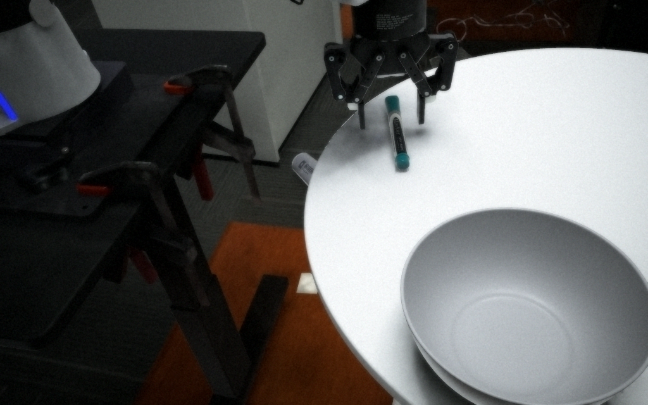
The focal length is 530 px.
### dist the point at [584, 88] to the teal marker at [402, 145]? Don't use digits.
two hundred sixty-two millimetres

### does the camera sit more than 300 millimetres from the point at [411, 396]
yes

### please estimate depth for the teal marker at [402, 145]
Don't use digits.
five hundred ninety-eight millimetres

